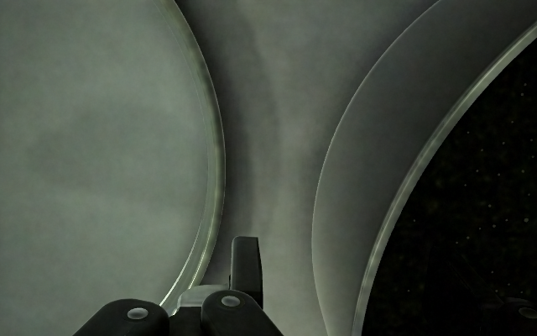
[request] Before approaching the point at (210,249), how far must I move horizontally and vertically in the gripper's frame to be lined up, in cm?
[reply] left: 4.2, down: 2.0
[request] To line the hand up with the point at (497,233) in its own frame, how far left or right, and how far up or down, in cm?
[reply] right: 8.1, down: 2.0
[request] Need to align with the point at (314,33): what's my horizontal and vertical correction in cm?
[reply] left: 0.0, up: 6.4
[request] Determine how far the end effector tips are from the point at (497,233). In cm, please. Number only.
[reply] 11.1
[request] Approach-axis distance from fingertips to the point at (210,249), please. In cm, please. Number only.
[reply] 6.0
